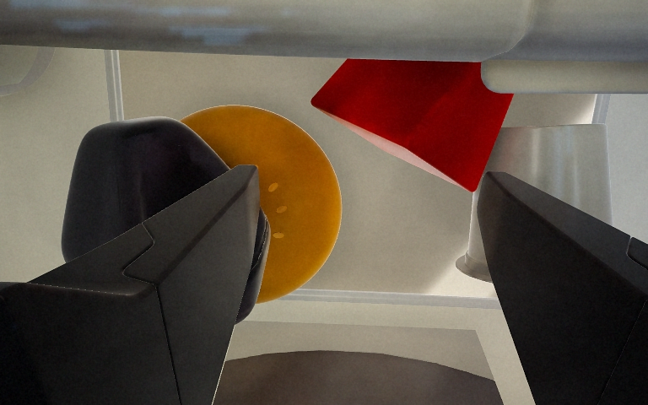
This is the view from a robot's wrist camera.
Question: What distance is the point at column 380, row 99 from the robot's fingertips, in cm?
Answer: 3.5 cm

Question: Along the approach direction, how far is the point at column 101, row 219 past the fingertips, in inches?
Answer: 0.3 in

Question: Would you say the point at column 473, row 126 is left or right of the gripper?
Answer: Right

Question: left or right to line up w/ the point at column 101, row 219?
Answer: Left

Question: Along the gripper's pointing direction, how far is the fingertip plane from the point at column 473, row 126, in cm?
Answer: 3.3 cm

